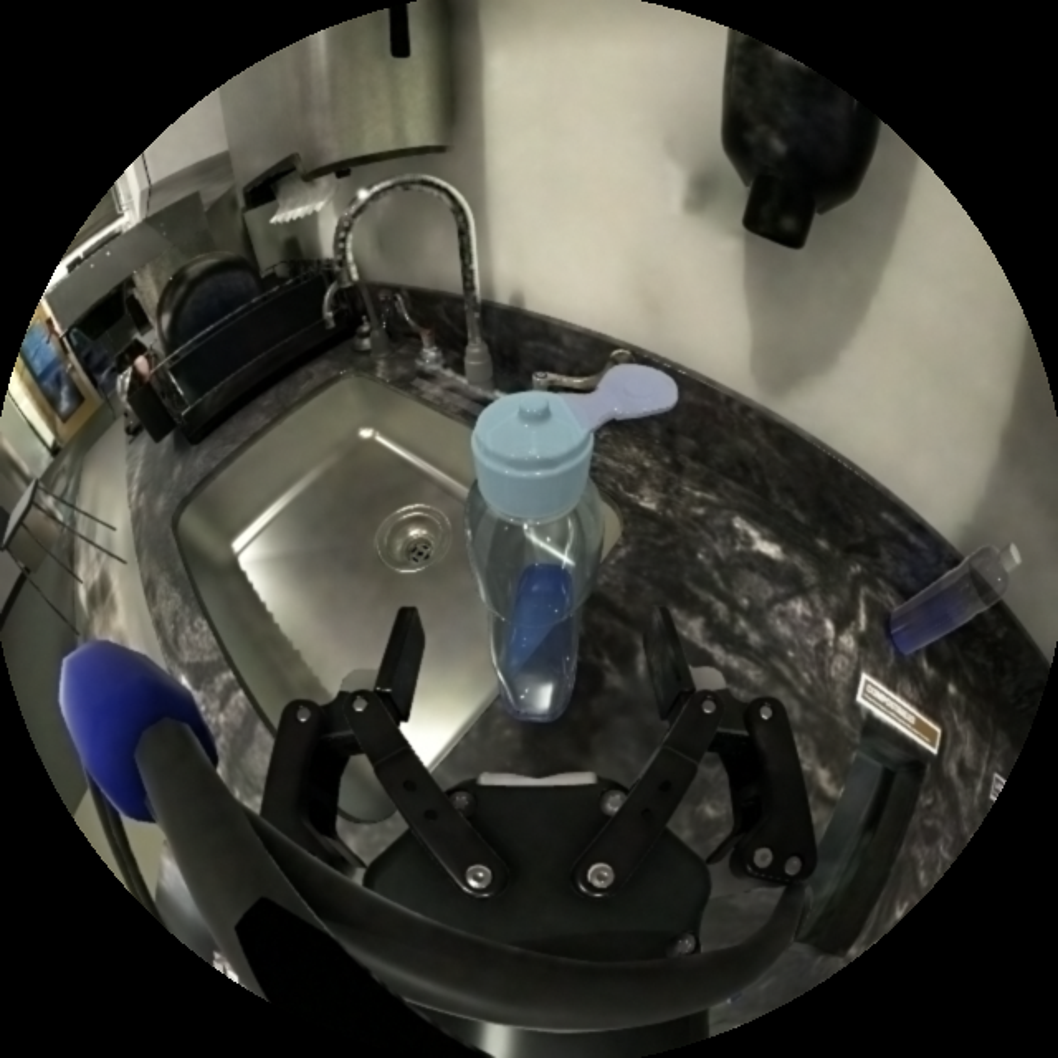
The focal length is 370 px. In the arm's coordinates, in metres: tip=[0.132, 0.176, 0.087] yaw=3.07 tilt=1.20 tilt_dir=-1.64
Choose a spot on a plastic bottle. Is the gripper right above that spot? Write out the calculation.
Plastic bottle: at (938, 615)
Spot straight below the gripper: (532, 655)
Offset right in the picture ~ 0.408 m
Offset up in the picture ~ -0.017 m (measured in the arm's xy plane; from this camera angle, the point appears above the landing spot)
Picture right, in the arm's axes = (cos(yaw), sin(yaw)) = (cos(3.07), sin(3.07)) = (-0.997, 0.072)
Picture up, in the arm's axes = (-sin(yaw), cos(yaw)) = (-0.072, -0.997)
Move = offset right * picture right + offset up * picture up = 0.408 * (-0.997, 0.072) + (-0.017) * (-0.072, -0.997) = (-0.406, 0.046) m
New position = tip + move = (0.132, 0.176) + (-0.406, 0.046) = (-0.274, 0.222) m
Distance to move = sqrt((-0.406)**2 + 0.046**2) = 0.409 m
Lined up (within 0.02 m)? 0.409 >= 0.02, so no
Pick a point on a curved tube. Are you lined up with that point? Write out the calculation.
Curved tube: at (460, 207)
Spot straight below the gripper: (532, 655)
Offset right in the picture ~ -0.071 m
Offset up in the picture ~ 0.361 m
Picture right, in the arm's axes = (cos(yaw), sin(yaw)) = (cos(3.07), sin(3.07)) = (-0.997, 0.072)
Picture up, in the arm's axes = (-sin(yaw), cos(yaw)) = (-0.072, -0.997)
Move = offset right * picture right + offset up * picture up = -0.071 * (-0.997, 0.072) + 0.361 * (-0.072, -0.997) = (0.045, -0.365) m
New position = tip + move = (0.132, 0.176) + (0.045, -0.365) = (0.177, -0.189) m
Distance to move = sqrt(0.045**2 + (-0.365)**2) = 0.368 m
Lined up (within 0.02 m)? 0.368 >= 0.02, so no
